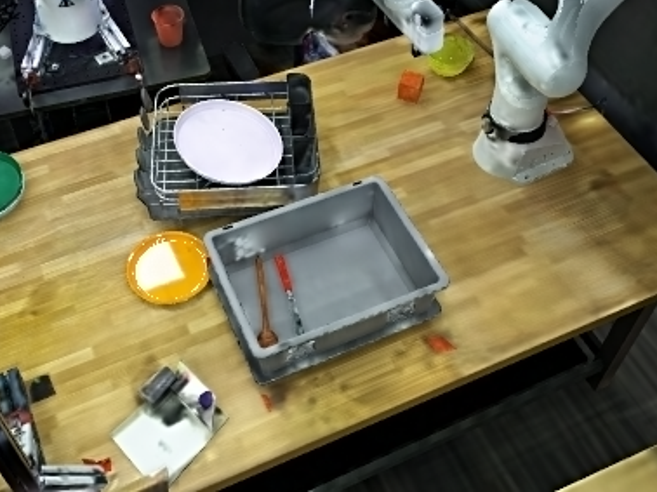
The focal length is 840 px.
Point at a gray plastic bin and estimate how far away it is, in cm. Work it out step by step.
Location: (341, 282)
Opposite edges: (226, 312), (420, 235)
Apparent size = √((420 - 226)² + (312 - 235)²) = 209 px
Physical size ≈ 40.9 cm
Distance = focal length · physical size / apparent size = 840 · 40.9 / 209 = 164.4 cm
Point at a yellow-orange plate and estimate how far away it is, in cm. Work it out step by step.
Location: (171, 277)
Opposite edges: (127, 267), (206, 267)
Apparent size = 206 - 127 = 79 px
Physical size ≈ 16.4 cm
Distance = focal length · physical size / apparent size = 840 · 16.4 / 79 = 174.4 cm
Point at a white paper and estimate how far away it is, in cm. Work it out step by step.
Location: (146, 432)
Opposite edges: (134, 465), (208, 388)
Apparent size = √((208 - 134)² + (465 - 388)²) = 107 px
Physical size ≈ 18.2 cm
Distance = focal length · physical size / apparent size = 840 · 18.2 / 107 = 142.9 cm
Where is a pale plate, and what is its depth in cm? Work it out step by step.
Location: (242, 153)
Opposite edges: (173, 141), (281, 141)
Apparent size = 281 - 173 = 108 px
Physical size ≈ 24.2 cm
Distance = focal length · physical size / apparent size = 840 · 24.2 / 108 = 188.2 cm
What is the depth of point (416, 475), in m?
2.15
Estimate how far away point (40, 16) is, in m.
2.00
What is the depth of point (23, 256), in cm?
175.9
